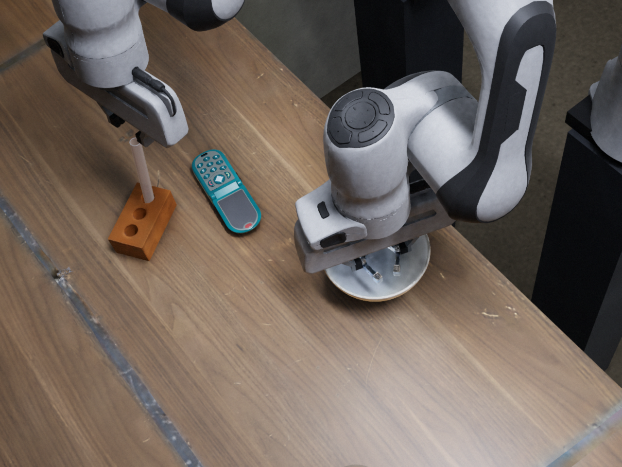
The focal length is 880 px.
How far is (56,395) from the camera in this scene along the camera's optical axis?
1153 mm

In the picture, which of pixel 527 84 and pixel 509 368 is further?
pixel 509 368

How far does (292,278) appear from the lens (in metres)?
1.201

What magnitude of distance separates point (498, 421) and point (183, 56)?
767 millimetres

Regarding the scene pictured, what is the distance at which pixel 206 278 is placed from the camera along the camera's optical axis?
3.990 feet

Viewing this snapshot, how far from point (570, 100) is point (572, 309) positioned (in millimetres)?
933

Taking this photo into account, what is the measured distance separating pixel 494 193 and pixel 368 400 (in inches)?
13.83

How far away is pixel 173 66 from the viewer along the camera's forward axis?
1424mm

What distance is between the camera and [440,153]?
0.897 meters

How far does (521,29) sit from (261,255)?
22.37 inches

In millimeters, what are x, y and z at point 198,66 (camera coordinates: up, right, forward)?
(269, -181, 1418)

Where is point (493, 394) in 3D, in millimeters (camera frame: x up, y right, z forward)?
(-199, 226, 1085)

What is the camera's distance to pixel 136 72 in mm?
1012

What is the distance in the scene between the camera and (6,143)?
1.383 metres

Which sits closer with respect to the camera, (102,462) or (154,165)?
(102,462)

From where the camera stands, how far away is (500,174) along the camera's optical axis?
34.09 inches

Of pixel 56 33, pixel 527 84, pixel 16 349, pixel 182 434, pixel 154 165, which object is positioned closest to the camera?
pixel 527 84
